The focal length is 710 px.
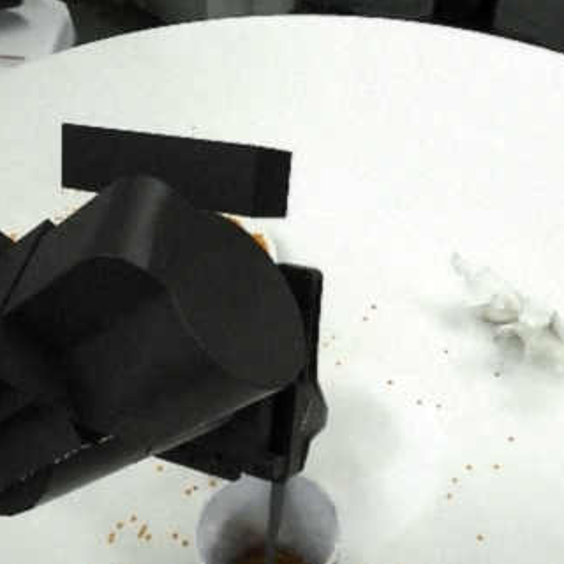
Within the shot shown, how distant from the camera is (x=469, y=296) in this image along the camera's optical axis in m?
0.67

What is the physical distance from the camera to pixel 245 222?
0.78m

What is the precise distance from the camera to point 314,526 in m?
0.46

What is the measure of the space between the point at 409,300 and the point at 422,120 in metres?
0.36

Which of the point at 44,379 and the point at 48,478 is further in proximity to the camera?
the point at 48,478

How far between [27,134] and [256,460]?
73.2 centimetres

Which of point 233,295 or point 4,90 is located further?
point 4,90

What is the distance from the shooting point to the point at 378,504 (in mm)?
534

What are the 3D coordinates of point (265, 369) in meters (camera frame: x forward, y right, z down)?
(0.201, -0.004, 0.025)

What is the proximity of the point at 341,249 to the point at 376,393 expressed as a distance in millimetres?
203

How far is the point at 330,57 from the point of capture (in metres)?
1.11

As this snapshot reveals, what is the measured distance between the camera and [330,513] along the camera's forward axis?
0.43 meters

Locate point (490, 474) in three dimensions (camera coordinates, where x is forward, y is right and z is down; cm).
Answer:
(55.1, 17.1, 15.7)

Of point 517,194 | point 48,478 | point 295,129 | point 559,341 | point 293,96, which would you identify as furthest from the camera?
point 293,96

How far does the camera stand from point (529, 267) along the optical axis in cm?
74.9

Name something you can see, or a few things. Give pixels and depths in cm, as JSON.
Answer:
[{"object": "crumpled white sheet", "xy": [522, 333], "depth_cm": 63.7}, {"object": "spoon", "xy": [274, 520], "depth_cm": 44.4}]

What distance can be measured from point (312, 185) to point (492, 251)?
22.7cm

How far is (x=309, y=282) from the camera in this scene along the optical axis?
0.32 metres
